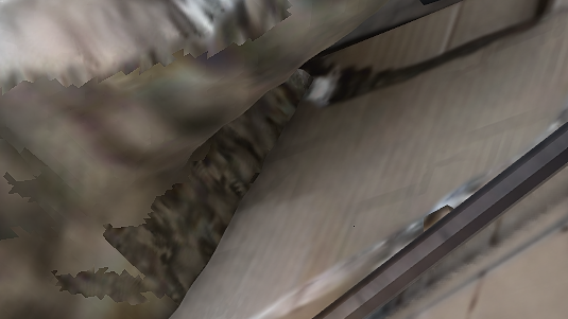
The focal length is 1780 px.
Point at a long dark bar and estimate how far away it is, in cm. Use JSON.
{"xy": [367, 301], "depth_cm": 83.3}
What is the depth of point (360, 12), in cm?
86.7
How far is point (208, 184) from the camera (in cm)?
101.3
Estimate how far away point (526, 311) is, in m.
0.773
